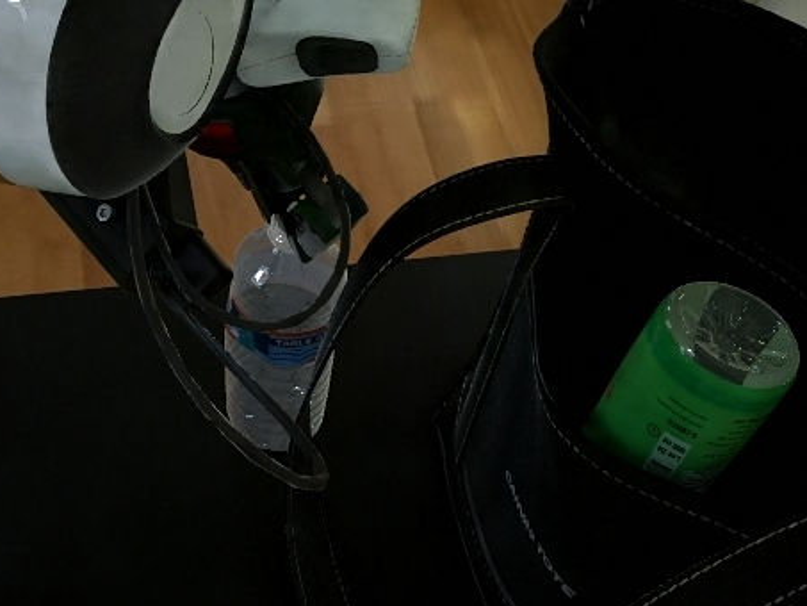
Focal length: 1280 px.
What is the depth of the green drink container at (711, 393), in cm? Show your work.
True span ≈ 6.5 cm
Endpoints: (634, 342), (759, 425)
Span in the image = √((759 − 634)² + (425 − 342)²) = 150 px
Distance = focal length × true span / span in the image = 1280 × 6.5 / 150 = 55.5 cm
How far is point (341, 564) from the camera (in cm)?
79.0
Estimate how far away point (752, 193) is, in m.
0.731
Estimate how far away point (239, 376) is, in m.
0.472
